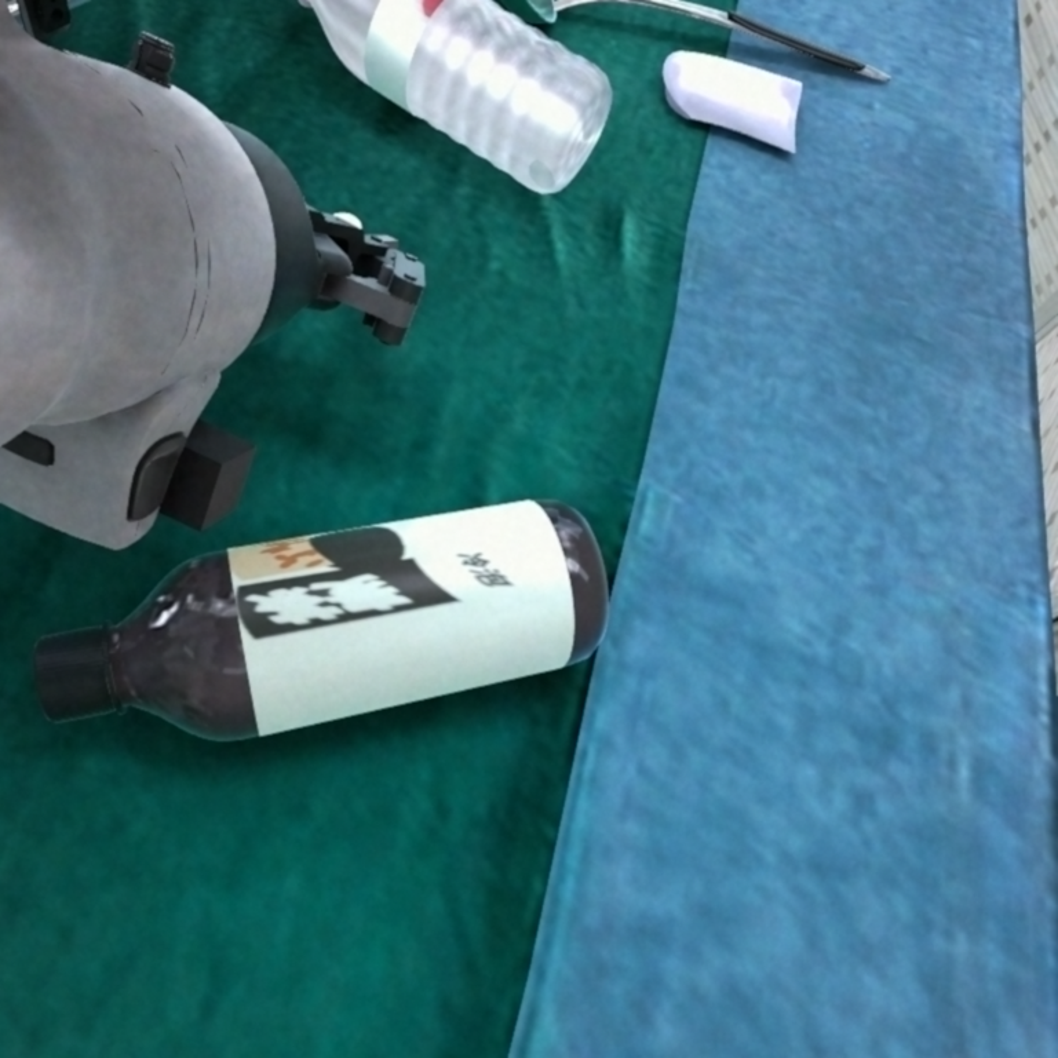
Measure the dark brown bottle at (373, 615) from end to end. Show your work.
Physical size ~ 16.6 cm
Edge pixels: (111, 668), (604, 570)
Size in pixels = sqrt((604 - 111)**2 + (668 - 570)**2) = 503 px
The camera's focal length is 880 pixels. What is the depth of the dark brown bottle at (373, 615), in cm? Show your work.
Distance = focal length * physical size / size in pixels = 880 * 16.6 / 503 = 29.0 cm
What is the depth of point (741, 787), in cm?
35.6
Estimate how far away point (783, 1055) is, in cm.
31.4
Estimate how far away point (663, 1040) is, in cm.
30.8
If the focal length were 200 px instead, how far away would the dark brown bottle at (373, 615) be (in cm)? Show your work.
Distance = focal length * physical size / size in pixels = 200 * 16.6 / 503 = 6.6 cm
